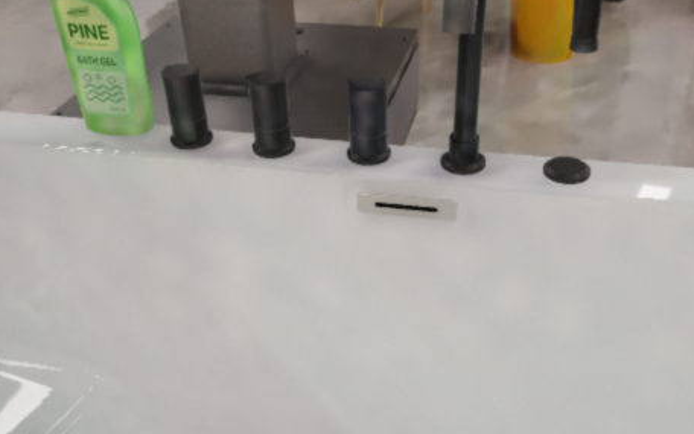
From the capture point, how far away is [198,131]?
0.840 m

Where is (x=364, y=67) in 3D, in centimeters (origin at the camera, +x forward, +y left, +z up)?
(136.1, -3.1, 25.9)

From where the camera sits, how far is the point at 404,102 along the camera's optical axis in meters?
1.421

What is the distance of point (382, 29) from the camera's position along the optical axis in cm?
151.2

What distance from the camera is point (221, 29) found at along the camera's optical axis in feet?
4.069

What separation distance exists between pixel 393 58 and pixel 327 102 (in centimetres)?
20.6

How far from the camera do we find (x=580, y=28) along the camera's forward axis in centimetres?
68.3

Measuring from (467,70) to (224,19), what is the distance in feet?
2.015

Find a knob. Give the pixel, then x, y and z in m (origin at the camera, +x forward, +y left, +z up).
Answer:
(181, 79), at (0.803, 0.169, 0.140)

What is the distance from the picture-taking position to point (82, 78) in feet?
2.793

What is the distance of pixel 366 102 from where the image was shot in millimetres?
764

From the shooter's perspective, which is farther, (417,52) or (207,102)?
(417,52)

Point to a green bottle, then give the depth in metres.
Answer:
(99, 47), 0.825 metres

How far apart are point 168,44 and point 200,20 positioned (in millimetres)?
268

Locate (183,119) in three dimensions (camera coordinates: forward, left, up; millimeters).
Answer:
(827, 172, 103)

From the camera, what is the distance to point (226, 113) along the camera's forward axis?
1230 millimetres

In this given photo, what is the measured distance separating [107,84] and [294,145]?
0.699 feet

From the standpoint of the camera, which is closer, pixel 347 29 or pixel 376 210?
pixel 376 210

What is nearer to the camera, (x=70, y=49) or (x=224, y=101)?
(x=70, y=49)
